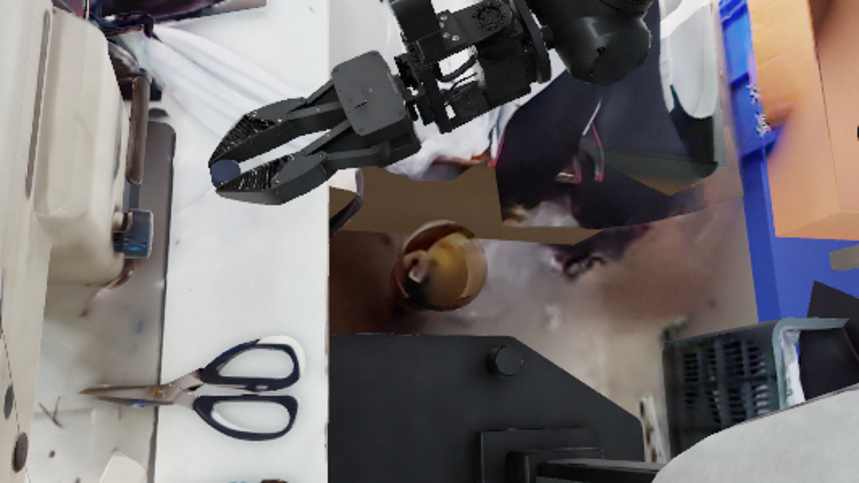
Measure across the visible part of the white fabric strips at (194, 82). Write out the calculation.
Real span ≈ 3.9 cm
Edges: (181, 104), (203, 69)
Span in pixels = √((203 - 181)² + (104 - 69)²) = 41 px
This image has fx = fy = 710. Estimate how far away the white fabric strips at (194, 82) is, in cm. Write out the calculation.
Depth = focal length · real span / span in pixels = 710 · 3.9 / 41 = 67.5 cm
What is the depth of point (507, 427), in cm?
123.8
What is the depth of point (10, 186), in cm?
38.5
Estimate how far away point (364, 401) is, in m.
1.152
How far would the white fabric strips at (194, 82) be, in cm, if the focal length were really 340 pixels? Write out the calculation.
Depth = focal length · real span / span in pixels = 340 · 3.9 / 41 = 32.3 cm
